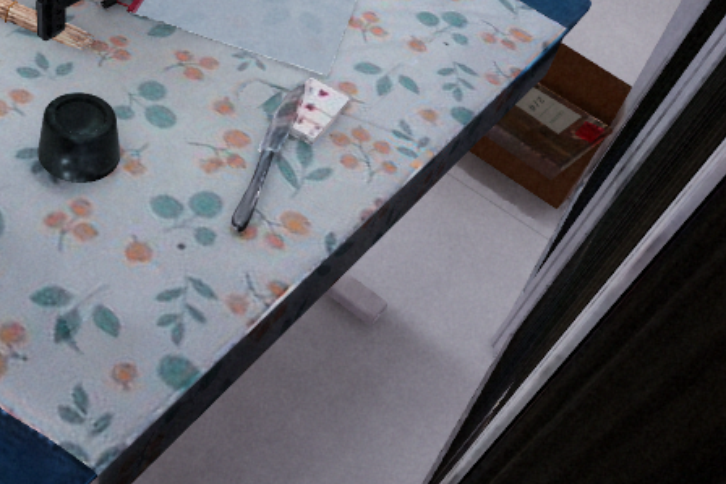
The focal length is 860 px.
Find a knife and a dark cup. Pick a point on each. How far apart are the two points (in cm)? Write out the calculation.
Knife: at (256, 183), depth ≈ 82.5 cm
Dark cup: at (83, 136), depth ≈ 77.2 cm
Offset in the image plane ≈ 15.9 cm
Depth offset = 82.5 - 77.2 = 5.3 cm
Total distance = √(offset in the image plane² + depth offset²) = √(15.9² + 5.3²) = 16.8 cm
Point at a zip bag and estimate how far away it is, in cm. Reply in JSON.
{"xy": [313, 28], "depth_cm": 101.4}
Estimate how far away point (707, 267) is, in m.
0.561
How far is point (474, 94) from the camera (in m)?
0.995
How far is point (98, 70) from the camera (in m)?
0.904
